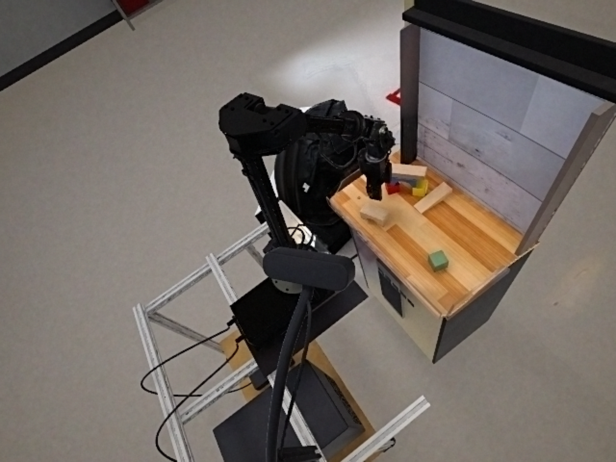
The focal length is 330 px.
Distance of the wooden plank @ column 415, row 171 from the lens (centimeters)? A rough figure will do. Tell me briefly.
Answer:
I'd say 74 cm.
Compute the norm of the vector from the wooden plank @ column 415, row 171 to the green block @ column 436, row 265. I need it in centimeters. A rough figure will do. Tell me briefly.
Answer:
About 22 cm, straight-line.
Can you tell how far the green block @ column 436, row 265 is from the camera (centimeters)? A rough figure will do. Tell me briefly.
Answer:
The depth is 66 cm.
If I'm looking through this camera, how far away is the natural wood arch block @ column 383, row 214 (centimeters)? A rough figure will do. Tell me briefly.
Answer:
76 cm from the camera.
whether the surface at column 200, row 274 is farther from the viewer than the surface at column 330, row 175
Answer:
no
How far is the surface at column 277, row 389 away from the natural wood arch block @ column 383, row 214 (centimeters)? A rough figure will do. Tell me briefly.
Answer:
Straight line: 52 cm.
What's the z-distance of the surface at column 261, row 427 from the camera (centimeters)? A rough figure will do. Tell me briefly.
Answer:
Depth: 68 cm.
